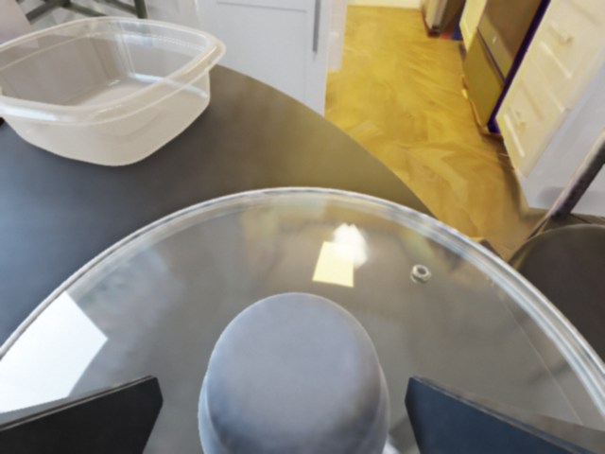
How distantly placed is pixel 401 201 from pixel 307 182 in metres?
0.07

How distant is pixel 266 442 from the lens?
81 millimetres

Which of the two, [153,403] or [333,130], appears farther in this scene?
[333,130]

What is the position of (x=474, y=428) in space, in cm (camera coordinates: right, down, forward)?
(3.2, 3.8, 6.2)

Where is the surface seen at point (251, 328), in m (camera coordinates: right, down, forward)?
(-0.015, 0.031, 0.099)

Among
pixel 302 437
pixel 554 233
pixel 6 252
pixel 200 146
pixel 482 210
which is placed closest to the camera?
pixel 302 437

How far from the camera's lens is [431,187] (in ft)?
4.47

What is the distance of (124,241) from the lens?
18.7cm

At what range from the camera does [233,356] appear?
94 millimetres

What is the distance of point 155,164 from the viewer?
0.26 metres

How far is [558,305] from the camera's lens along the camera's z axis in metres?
0.48

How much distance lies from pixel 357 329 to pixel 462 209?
132.9 cm

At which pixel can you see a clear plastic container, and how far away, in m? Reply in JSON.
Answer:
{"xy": [97, 98], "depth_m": 0.325}

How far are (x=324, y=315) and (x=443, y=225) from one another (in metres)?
0.12

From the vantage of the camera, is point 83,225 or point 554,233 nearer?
point 83,225

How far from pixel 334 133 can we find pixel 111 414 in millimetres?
254

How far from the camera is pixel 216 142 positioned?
0.904ft

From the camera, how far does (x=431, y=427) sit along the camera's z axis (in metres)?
0.08
